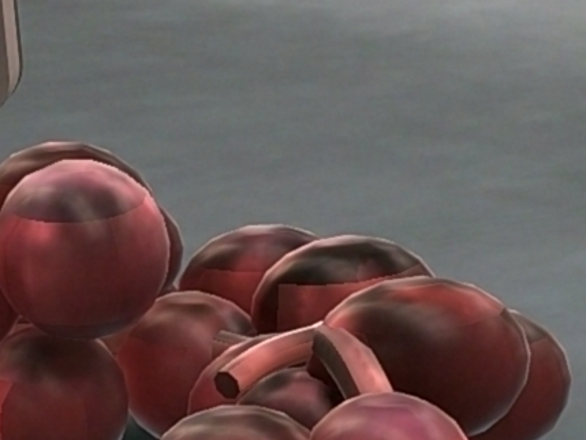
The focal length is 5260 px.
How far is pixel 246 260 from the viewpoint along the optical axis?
1.893 ft

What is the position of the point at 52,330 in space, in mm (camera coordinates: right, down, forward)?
(-25, 12, 550)

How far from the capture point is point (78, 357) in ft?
1.819

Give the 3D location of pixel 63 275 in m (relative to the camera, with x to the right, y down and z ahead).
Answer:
(-0.024, 0.006, 0.544)

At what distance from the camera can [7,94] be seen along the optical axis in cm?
51.3

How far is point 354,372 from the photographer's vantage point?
0.528 metres

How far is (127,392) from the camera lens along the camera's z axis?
1.840 ft

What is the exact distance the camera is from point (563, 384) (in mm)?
549

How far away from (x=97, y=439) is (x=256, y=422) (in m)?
0.034

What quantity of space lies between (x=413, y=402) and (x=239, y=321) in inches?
1.96

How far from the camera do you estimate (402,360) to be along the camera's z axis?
0.531 metres

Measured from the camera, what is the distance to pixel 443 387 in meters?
0.532

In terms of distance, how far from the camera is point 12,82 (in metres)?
0.514

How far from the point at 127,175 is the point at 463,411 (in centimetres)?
4.7

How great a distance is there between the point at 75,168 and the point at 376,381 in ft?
0.151

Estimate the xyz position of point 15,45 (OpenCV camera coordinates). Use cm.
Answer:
(-2.7, -1.7, 51.5)

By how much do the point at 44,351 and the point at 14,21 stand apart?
51mm
